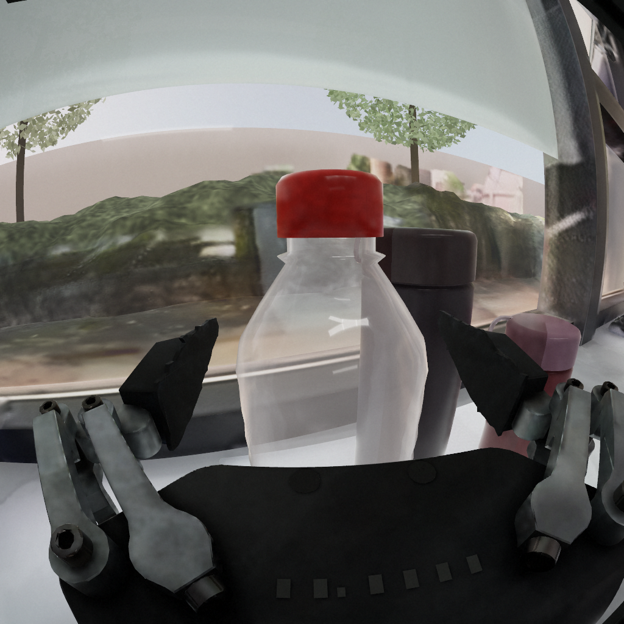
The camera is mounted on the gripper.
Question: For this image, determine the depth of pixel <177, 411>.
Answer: 3.1 inches

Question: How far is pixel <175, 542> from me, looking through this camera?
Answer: 1.1 inches

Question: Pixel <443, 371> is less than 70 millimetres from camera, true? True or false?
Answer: false

